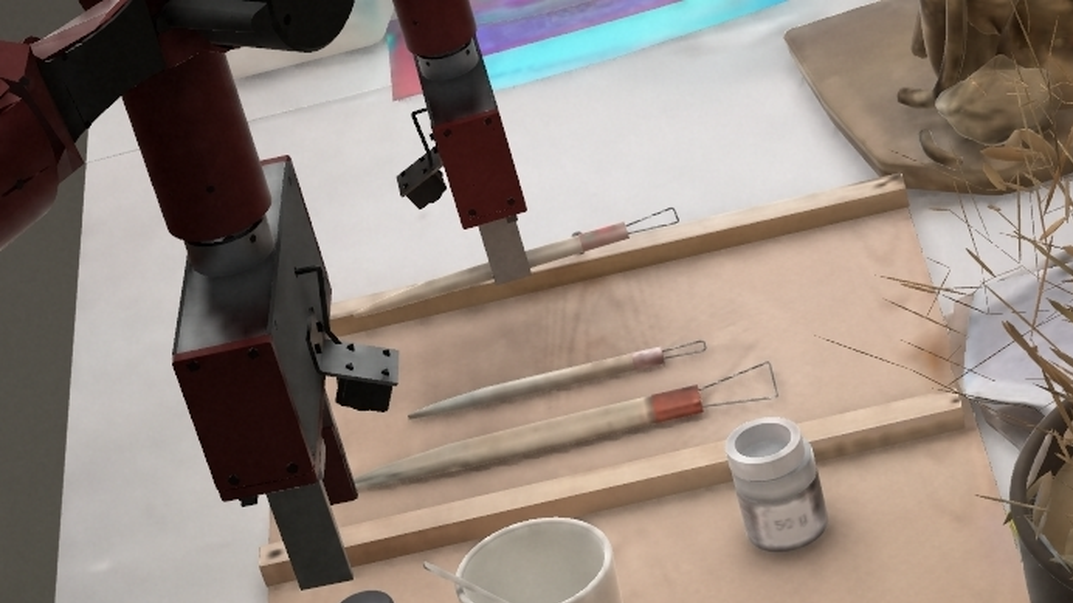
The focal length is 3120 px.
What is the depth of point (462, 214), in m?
1.954
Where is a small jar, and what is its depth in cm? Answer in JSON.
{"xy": [785, 526], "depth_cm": 181.9}
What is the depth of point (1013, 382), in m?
1.892
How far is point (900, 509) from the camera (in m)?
1.840
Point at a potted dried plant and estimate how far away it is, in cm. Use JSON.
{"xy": [1064, 507], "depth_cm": 151.7}
